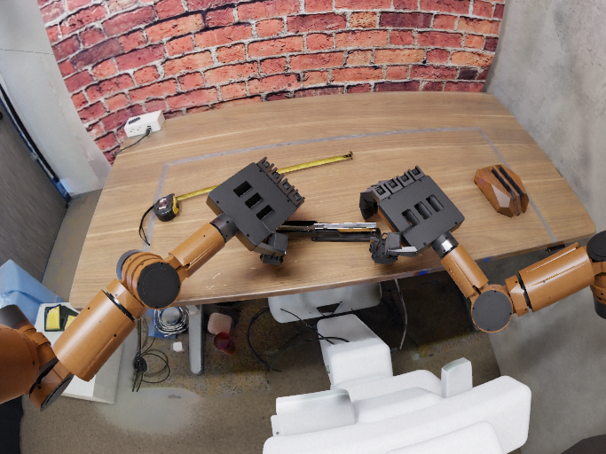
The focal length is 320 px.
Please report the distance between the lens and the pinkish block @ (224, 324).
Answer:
I'd estimate 144.6 cm.
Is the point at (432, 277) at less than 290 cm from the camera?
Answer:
Yes.
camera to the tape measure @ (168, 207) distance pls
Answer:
It's about 75.5 cm away.
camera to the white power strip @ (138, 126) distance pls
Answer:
Estimated at 99.8 cm.
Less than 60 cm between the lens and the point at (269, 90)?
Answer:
No.
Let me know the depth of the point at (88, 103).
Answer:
Approximately 93.2 cm.
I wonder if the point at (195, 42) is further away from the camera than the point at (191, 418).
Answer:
No.
